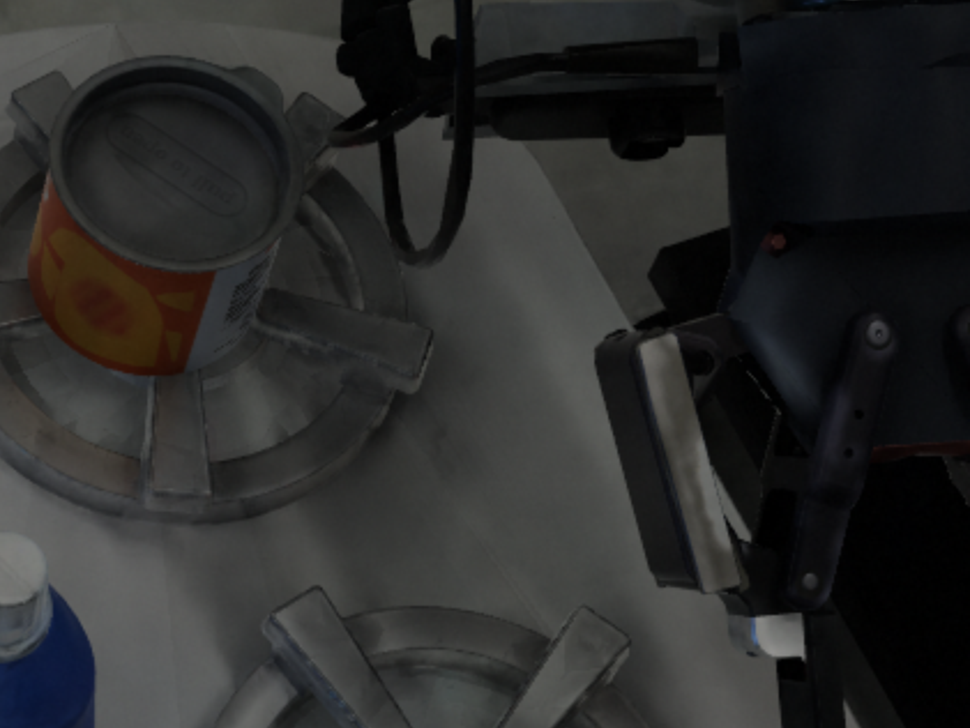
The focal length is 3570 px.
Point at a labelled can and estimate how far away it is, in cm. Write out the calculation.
Position in the image: (67, 279)
Opposite edges: (27, 255), (252, 320)
Size in the image = √((252 − 27)² + (320 − 255)²) = 234 px
Actual size ≈ 6.2 cm
Distance from the camera = focal length × actual size / size in the image = 3570 × 6.2 / 234 = 94.6 cm
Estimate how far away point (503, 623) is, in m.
0.94
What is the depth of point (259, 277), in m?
0.92
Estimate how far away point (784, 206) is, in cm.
79.7
